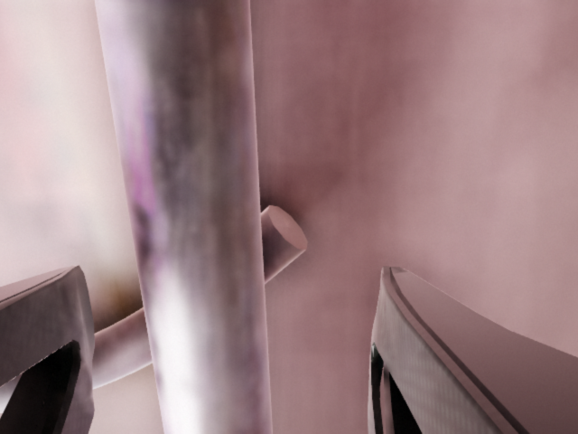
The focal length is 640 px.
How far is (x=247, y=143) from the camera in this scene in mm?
86

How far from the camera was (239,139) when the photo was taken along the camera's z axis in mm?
85

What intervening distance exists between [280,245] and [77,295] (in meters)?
0.033

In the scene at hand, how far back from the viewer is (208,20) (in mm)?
75

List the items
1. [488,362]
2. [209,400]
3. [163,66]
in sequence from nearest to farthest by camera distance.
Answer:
1. [488,362]
2. [163,66]
3. [209,400]

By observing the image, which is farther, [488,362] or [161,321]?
[161,321]

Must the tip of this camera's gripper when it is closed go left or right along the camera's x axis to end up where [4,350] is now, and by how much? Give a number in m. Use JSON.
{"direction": "left", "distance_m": 0.022}

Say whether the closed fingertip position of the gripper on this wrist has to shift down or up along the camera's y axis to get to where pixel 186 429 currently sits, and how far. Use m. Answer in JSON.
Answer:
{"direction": "down", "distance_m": 0.021}

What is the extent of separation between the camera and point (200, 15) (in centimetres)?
7.5

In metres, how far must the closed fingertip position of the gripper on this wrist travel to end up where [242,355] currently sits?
0.008

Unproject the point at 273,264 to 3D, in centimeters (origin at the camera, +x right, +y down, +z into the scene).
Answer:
(-0.3, 0.8, 10.9)

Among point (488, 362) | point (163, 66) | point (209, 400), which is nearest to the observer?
point (488, 362)

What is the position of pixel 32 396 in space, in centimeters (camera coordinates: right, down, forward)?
(-3.5, 2.4, 8.8)

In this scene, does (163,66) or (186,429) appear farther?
(186,429)

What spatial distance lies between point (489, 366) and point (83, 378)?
0.205 feet

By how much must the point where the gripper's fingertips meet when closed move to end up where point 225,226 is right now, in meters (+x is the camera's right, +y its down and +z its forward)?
(0.000, -0.012, -0.009)

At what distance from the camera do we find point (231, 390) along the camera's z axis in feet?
0.331

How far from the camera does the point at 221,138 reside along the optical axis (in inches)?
3.24

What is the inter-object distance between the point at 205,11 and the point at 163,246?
32mm

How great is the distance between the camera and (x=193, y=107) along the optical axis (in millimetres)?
79

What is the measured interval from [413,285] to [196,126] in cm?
3.5

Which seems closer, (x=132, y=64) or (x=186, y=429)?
(x=132, y=64)

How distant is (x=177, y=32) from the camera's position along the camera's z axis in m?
0.075

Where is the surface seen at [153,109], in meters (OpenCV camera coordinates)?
(-0.016, -0.013, 0.079)

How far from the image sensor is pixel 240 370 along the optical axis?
3.95 inches
